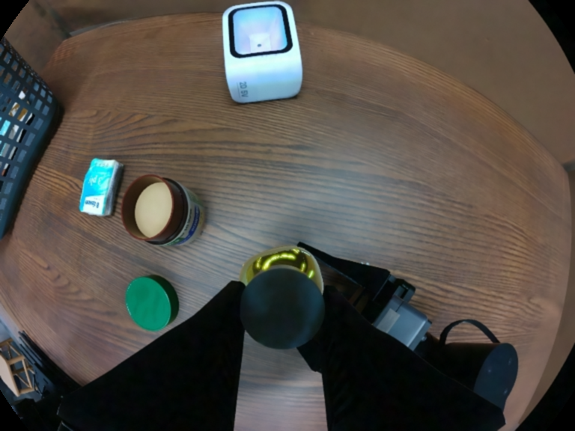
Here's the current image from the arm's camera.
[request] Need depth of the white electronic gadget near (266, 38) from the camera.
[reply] The camera sees the white electronic gadget near (266, 38) at a depth of 247 millimeters.
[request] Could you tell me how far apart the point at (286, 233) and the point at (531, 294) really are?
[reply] The point at (531, 294) lies at a distance from the point at (286, 233) of about 510 millimeters.
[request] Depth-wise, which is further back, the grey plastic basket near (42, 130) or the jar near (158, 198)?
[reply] Looking at the grey plastic basket near (42, 130) and the jar near (158, 198), the one further back is the grey plastic basket.
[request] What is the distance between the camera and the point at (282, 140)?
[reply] The point at (282, 140) sits 274 millimeters from the camera.
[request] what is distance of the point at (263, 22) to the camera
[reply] The point at (263, 22) lies at roughly 227 millimeters from the camera.
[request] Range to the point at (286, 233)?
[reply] The distance from the camera to the point at (286, 233) is 260 millimeters.
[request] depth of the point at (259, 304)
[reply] The range from the camera to the point at (259, 304) is 78 millimeters.
